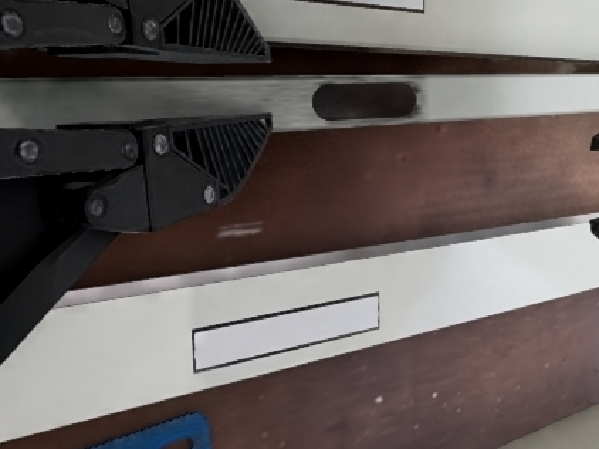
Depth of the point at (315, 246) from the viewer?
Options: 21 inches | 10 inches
10 inches

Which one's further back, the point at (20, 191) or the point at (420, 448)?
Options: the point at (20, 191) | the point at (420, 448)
the point at (420, 448)

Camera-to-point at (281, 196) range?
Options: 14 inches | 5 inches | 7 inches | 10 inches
10 inches

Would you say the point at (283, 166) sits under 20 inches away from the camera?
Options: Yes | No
Yes

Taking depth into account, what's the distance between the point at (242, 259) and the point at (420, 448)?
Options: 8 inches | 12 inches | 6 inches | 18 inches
6 inches

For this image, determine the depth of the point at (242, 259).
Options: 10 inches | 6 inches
10 inches

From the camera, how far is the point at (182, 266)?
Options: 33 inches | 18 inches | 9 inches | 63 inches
9 inches

